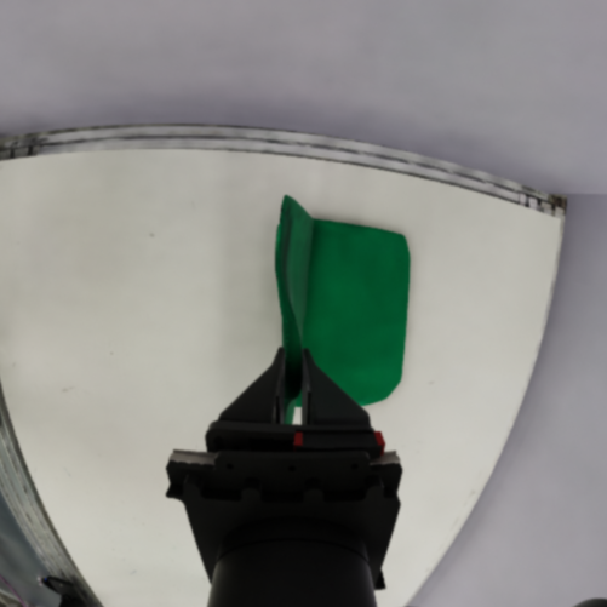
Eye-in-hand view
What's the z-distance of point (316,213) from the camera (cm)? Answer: 29.5 centimetres
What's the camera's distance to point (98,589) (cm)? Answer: 42.0 centimetres
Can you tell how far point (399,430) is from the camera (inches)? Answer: 14.4 inches
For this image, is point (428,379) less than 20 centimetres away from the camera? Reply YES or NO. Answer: NO
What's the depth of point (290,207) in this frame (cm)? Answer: 19.2 centimetres
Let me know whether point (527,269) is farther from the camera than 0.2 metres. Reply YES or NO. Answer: YES
